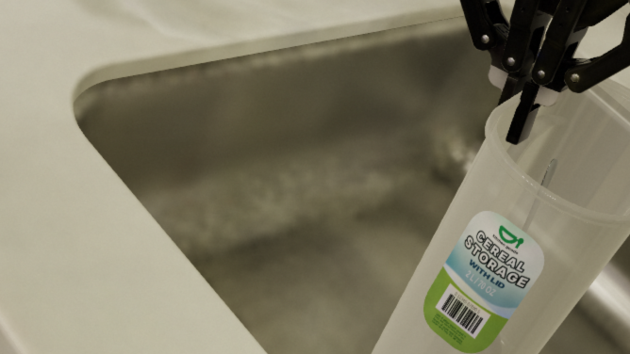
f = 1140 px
In camera coordinates, the translucent plastic container near (467, 335) has a depth of 619 millimetres.
The translucent plastic container near (467, 335) and the surface at (205, 7) sit about 260 millimetres from each other.
The surface at (278, 107) lies at roughly 763 millimetres from the camera.
The camera sees the surface at (123, 345) at a depth of 481 millimetres.
Along the viewing axis, the surface at (205, 7) lies beyond the surface at (188, 310) by 200 millimetres.
In camera coordinates, the surface at (492, 333) has a depth of 614 millimetres.
